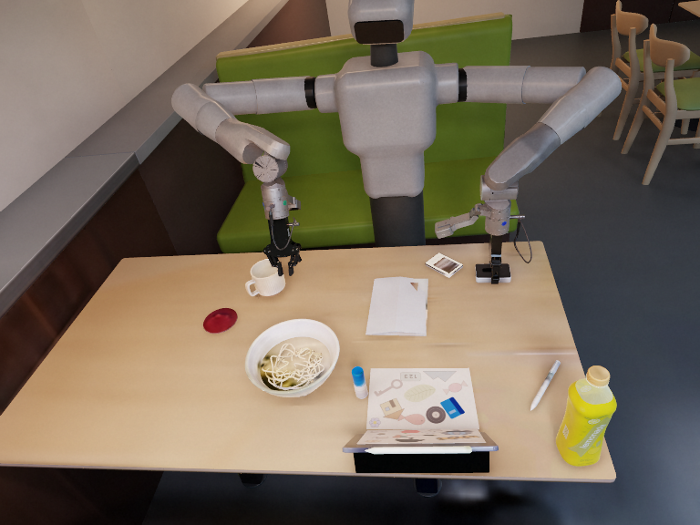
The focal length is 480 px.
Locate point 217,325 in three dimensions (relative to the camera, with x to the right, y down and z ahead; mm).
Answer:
(-352, 168, 1275)

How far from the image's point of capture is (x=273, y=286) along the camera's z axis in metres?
1.307

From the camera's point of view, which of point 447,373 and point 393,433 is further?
point 447,373

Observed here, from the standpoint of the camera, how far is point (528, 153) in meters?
1.054

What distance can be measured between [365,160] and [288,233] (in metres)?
0.365

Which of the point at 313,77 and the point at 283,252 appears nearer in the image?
the point at 283,252

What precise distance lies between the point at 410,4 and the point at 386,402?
88.5cm

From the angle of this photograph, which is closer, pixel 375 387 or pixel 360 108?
pixel 375 387

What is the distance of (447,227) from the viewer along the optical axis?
1.193m

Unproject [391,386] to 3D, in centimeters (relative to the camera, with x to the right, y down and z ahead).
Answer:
(9.1, 27.2, 105.0)

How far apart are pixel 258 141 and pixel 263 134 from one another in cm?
2.0

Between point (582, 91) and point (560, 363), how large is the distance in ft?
1.978

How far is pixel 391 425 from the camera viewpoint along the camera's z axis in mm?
977

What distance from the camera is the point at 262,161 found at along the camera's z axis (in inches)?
42.21

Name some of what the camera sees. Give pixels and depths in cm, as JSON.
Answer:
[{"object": "white bowl", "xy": [269, 363], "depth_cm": 106.8}, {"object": "yellow drink bottle", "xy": [591, 412], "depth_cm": 75.9}, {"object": "stylus", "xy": [416, 448], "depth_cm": 77.0}, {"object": "cream mug", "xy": [275, 285], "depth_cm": 130.9}, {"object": "flat sticker sheet", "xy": [426, 387], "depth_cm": 103.6}, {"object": "white paper sheets", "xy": [393, 310], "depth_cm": 121.7}]

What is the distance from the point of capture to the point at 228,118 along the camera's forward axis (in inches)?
45.21

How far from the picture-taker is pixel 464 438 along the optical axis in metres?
0.837

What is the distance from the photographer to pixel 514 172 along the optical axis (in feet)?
3.437
